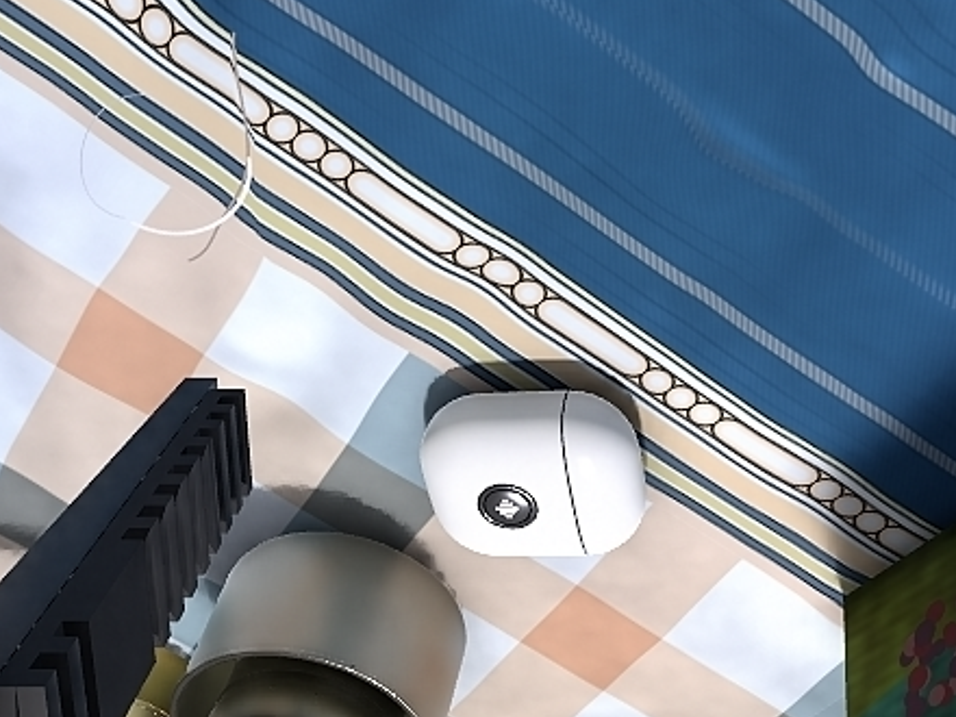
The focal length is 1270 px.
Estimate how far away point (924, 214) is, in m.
0.278
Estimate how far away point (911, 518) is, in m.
0.326
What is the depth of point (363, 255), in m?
0.302
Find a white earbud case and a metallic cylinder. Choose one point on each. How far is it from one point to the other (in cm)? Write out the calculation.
White earbud case: at (563, 459), depth ≈ 30.3 cm
Metallic cylinder: at (272, 611), depth ≈ 33.1 cm
Gap across the image ≈ 8.9 cm
Depth gap = 33.1 - 30.3 = 2.8 cm
Straight-line distance = sqrt(gap across the image^2 + depth gap^2) = sqrt(8.9^2 + 2.8^2) = 9.3 cm
